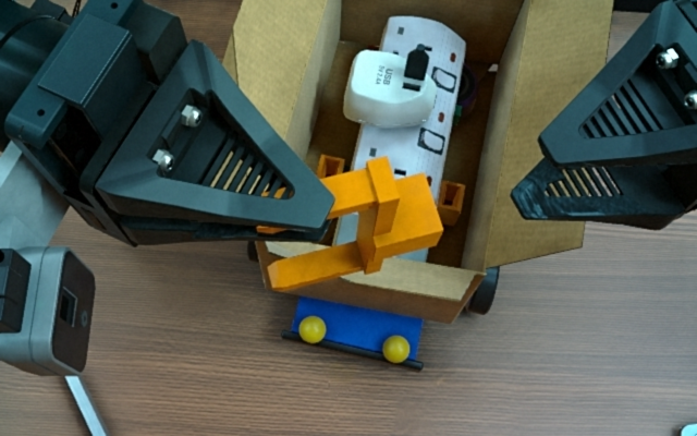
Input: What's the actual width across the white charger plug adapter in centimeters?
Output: 6.4
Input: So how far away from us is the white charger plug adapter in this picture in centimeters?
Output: 52.6
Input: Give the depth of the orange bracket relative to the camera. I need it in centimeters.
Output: 31.8
